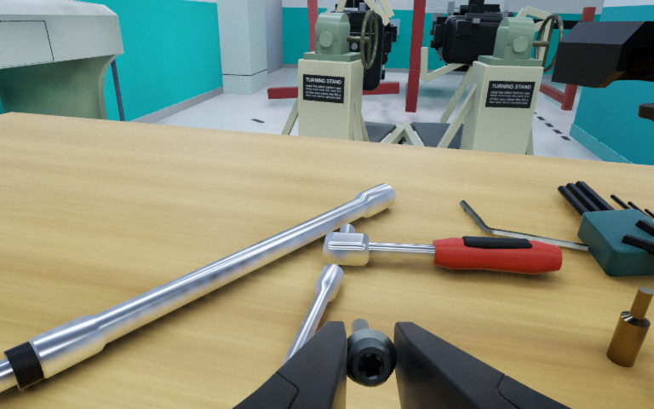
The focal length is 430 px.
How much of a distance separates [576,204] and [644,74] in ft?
0.61

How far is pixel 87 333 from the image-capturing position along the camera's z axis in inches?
7.72

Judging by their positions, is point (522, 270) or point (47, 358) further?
point (522, 270)

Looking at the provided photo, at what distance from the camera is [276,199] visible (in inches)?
15.08

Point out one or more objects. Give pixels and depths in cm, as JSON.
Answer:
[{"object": "silver socket extension bar", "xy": [328, 288], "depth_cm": 24.1}, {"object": "red-handled ratchet", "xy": [464, 258], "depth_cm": 27.1}, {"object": "bolt", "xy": [377, 349], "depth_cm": 9.5}, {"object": "small bent allen key", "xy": [503, 233], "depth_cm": 32.4}, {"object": "small brown socket", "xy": [629, 336], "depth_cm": 20.0}, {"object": "teal allen key holder", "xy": [618, 256], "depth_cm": 27.2}]

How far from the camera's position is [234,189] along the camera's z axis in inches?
15.86

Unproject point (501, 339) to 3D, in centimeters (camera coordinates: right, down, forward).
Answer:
(9.0, 7.0, 22.3)

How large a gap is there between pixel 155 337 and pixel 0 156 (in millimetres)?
396

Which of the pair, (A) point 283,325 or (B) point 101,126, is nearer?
(A) point 283,325

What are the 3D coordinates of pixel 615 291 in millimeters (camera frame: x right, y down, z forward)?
(176, 53, 264)

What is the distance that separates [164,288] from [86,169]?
0.28m

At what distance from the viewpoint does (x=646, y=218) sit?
12.43 inches

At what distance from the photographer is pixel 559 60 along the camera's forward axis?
206 millimetres

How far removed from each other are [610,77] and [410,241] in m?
0.17

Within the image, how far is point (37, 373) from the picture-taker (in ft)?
0.60

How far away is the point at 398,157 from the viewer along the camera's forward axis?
1.663 ft

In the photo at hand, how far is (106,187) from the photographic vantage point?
15.81 inches

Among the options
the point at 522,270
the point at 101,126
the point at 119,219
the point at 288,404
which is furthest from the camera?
the point at 101,126
